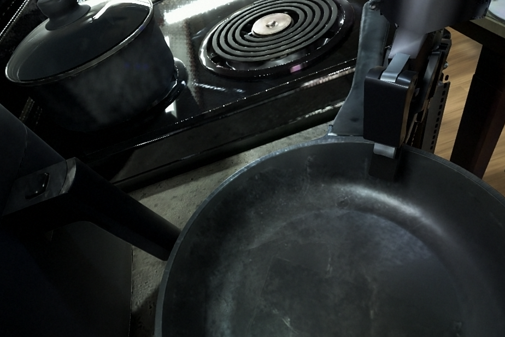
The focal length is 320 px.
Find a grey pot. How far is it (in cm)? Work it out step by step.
Position in the image: (151, 57)
Edge pixels: (44, 111), (169, 49)
Apparent span = sqrt((169 - 44)^2 + (111 - 49)^2) = 140 px
True span ≈ 16.9 cm
Depth = focal length * true span / apparent span = 320 * 16.9 / 140 = 38.6 cm
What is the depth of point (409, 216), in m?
0.293
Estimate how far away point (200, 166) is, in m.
0.428
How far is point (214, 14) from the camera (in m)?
0.580
